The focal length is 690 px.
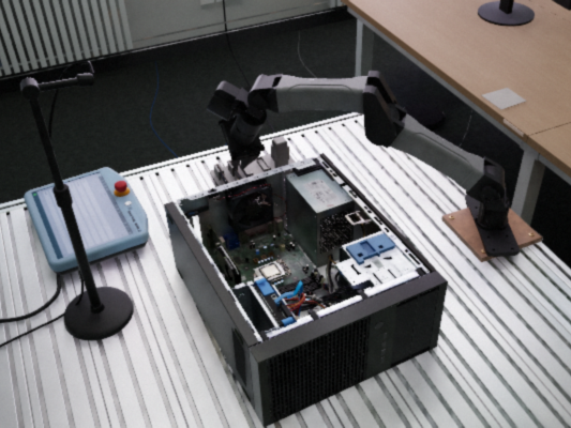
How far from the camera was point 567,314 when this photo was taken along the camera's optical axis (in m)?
1.334

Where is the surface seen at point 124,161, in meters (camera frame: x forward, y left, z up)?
(3.163, 0.735, 0.243)

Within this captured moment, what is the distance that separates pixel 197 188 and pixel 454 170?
619 millimetres

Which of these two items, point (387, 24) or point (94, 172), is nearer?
point (94, 172)

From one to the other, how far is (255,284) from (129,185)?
0.556 metres

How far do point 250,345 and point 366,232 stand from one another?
1.381ft

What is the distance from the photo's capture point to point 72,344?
131.8 centimetres

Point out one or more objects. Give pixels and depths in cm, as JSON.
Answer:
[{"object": "black computer case", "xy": [370, 311], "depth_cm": 112.3}, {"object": "paper", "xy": [496, 97], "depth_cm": 204.9}]

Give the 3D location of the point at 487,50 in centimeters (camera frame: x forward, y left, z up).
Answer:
(228.4, -67.4, 54.3)

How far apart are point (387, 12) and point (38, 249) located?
1.598 metres

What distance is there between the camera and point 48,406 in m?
1.213

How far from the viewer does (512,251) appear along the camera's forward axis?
4.707 ft

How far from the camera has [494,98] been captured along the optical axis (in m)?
2.044

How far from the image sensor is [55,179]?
1.147m

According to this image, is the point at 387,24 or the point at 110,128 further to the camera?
the point at 110,128

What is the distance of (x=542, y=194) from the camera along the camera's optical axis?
2883 mm

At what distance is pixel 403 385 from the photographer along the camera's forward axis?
1.220 meters

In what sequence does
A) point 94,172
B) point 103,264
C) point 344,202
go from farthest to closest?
point 94,172 → point 103,264 → point 344,202
